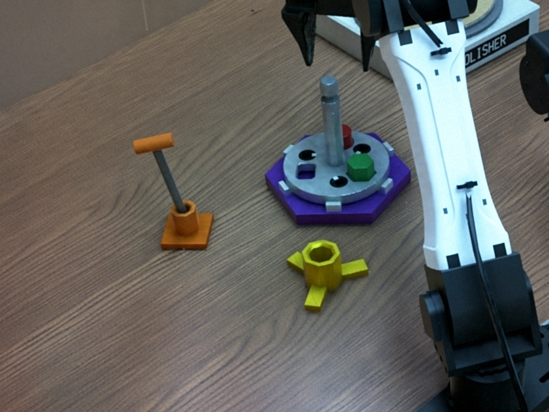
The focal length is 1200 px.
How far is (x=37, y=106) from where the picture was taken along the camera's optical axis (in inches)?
59.61

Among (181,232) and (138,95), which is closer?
(181,232)

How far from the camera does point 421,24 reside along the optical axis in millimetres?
937

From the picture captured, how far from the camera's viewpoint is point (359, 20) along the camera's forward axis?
0.992 m

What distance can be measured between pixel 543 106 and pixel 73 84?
68.1 centimetres

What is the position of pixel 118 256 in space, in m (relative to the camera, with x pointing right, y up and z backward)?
(-0.167, -0.054, -1.279)

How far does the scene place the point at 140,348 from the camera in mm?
1172

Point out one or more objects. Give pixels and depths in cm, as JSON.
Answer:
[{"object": "silver round plate", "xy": [320, 157], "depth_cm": 132.0}, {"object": "stand", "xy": [197, 230], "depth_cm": 128.2}, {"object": "yellow three-armed collar", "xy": [324, 252], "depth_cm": 120.9}]

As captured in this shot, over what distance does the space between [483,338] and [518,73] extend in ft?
1.785

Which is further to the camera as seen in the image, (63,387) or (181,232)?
(181,232)

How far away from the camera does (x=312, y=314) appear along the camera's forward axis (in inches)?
46.54

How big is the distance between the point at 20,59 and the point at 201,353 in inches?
21.03

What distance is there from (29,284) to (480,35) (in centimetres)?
61.3

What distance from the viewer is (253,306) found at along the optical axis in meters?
1.200

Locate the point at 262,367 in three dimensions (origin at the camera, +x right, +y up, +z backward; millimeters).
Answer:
(-11, -153, -1136)

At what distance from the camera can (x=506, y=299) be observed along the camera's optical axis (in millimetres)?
965

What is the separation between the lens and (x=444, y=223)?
96.3cm
